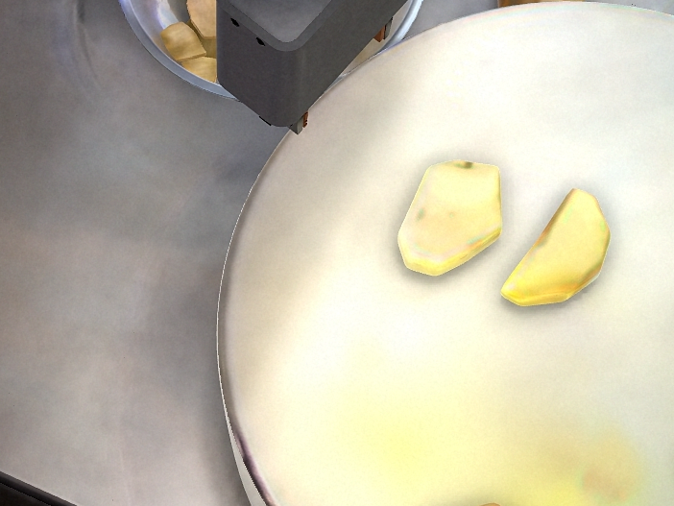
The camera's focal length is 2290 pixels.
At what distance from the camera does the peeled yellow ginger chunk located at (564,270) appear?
1.18m.
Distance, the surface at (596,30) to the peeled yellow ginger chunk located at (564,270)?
0.15m.
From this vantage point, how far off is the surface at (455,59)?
1.24m.
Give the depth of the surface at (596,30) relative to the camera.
1.25m.
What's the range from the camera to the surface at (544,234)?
1.19m.
